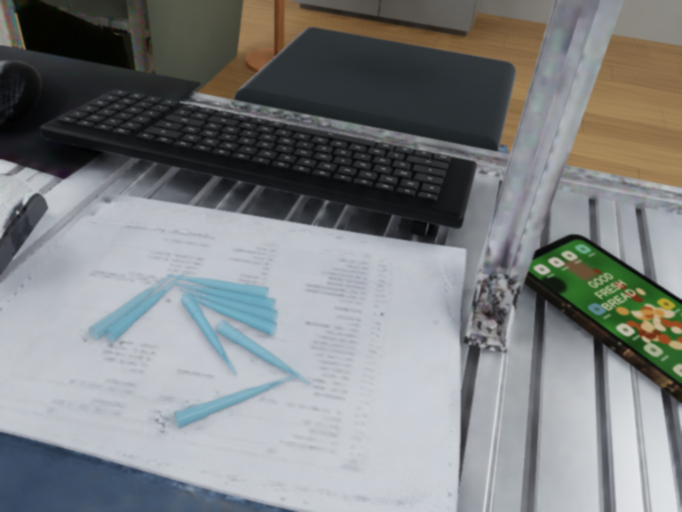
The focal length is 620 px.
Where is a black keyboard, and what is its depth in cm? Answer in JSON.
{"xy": [97, 122], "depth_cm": 54.0}
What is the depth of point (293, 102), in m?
1.268
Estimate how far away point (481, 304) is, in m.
0.420
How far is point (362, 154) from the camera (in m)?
0.536
